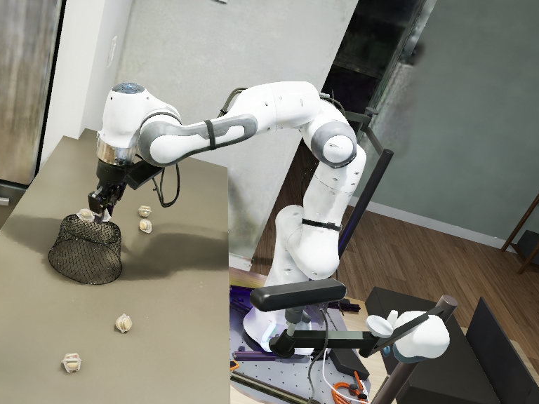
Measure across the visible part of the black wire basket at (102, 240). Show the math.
True span ≈ 18.0 cm
Edges: (54, 243), (119, 257)
Apparent span = √((119 - 54)² + (257 - 243)²) = 66 px
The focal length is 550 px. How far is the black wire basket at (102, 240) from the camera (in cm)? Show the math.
Distance from the camera = focal length · true span / apparent span = 550 · 18.0 / 66 = 150.0 cm
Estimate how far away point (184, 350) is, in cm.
128.8
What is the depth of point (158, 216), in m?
1.756
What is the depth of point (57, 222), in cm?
156.8
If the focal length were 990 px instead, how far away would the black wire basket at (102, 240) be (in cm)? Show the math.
Distance from the camera = focal length · true span / apparent span = 990 · 18.0 / 66 = 270.0 cm
